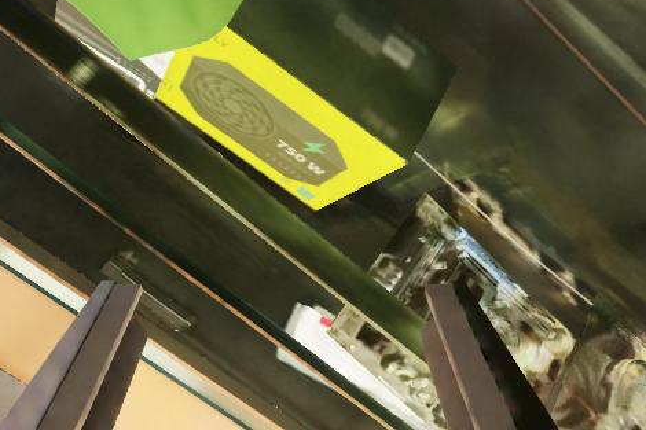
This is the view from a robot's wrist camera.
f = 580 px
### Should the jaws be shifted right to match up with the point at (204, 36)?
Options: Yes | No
No

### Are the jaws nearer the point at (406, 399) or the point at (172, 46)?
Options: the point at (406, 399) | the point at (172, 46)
the point at (172, 46)

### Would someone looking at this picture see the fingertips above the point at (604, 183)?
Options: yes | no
no

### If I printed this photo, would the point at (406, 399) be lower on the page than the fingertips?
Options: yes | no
yes

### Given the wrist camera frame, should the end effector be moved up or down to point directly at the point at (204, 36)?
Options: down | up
up

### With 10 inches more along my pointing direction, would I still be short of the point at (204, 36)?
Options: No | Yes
No

